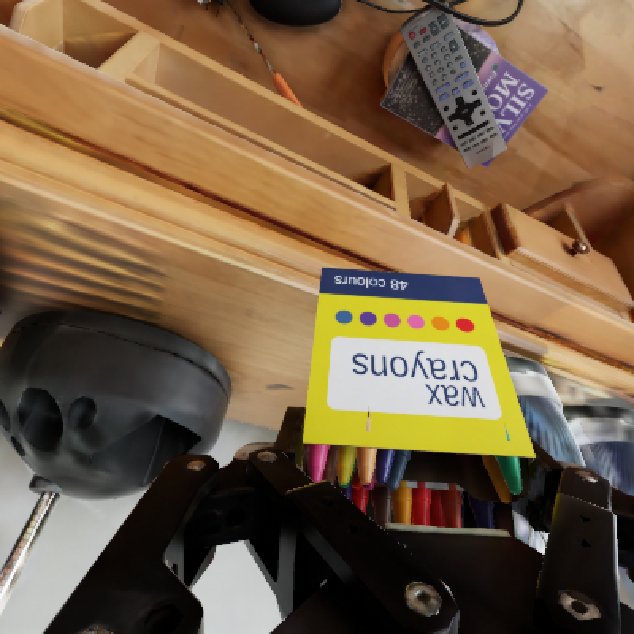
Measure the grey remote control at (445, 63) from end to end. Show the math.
Real size ≈ 18.9 cm
Opposite edges: (418, 9), (493, 158)
Size in the image = sqrt((493 - 418)^2 + (158 - 9)^2) = 167 px
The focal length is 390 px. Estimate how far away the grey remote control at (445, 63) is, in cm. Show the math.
Distance from the camera = focal length * real size / size in the image = 390 * 18.9 / 167 = 44.1 cm
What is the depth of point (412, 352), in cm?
14.5
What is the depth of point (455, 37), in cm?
41.1
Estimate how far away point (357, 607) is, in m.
0.068
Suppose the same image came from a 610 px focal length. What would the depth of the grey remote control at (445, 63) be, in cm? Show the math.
Distance from the camera = focal length * real size / size in the image = 610 * 18.9 / 167 = 69.0 cm
